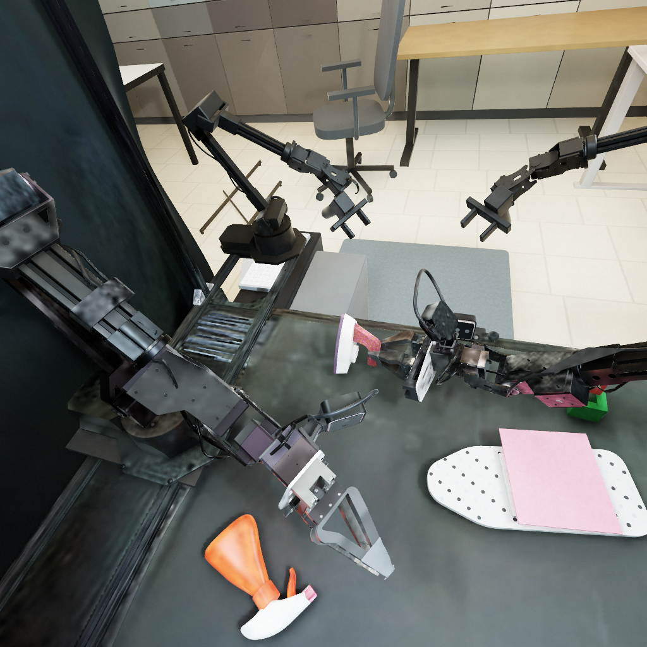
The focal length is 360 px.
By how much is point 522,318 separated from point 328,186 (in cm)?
130.9

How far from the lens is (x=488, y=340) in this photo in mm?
709

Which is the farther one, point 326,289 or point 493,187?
point 326,289

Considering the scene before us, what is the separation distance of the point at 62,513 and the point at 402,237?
2034mm

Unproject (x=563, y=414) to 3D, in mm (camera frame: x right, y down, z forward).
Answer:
(401, 153, 596)

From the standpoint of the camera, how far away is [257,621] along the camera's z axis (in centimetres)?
44.4

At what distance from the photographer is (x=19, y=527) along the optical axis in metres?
0.580

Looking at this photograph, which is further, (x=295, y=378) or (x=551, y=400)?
(x=295, y=378)

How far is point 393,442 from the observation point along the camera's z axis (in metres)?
0.599

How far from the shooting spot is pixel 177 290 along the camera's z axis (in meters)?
0.841

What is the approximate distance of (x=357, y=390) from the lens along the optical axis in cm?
67.1

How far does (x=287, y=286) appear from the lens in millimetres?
1266

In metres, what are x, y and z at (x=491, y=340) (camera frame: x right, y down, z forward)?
(0.335, 0.035, 0.708)

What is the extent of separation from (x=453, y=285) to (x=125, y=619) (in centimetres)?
178.4

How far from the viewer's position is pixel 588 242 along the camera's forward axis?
196.8 centimetres

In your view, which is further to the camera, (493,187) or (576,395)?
(493,187)

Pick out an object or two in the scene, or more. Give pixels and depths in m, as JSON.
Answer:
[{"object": "pink rectangular sheet", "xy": [555, 469], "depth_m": 0.497}]

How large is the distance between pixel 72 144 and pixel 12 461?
49.5 centimetres
